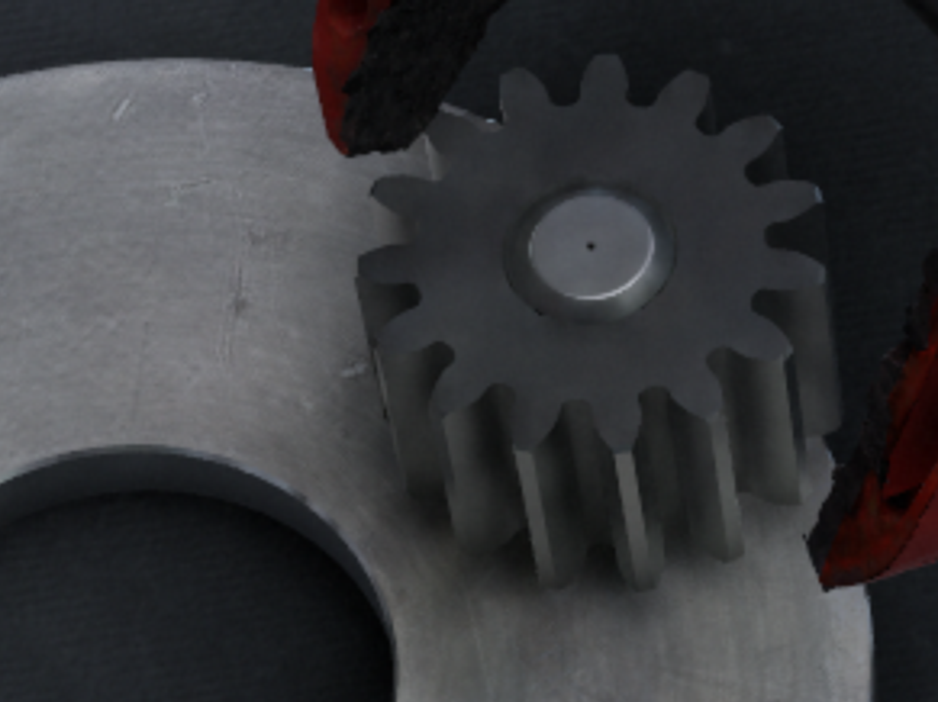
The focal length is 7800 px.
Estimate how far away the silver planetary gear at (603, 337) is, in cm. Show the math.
True span ≈ 4.4 cm
Endpoints: (566, 106), (644, 592)
Span in the image = sqrt((644 - 566)^2 + (592 - 106)^2) = 492 px
Distance = focal length * true span / span in the image = 7800 * 4.4 / 492 = 69.8 cm
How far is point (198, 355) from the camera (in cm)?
72.3
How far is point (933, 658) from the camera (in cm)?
71.1
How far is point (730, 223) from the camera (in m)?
0.70
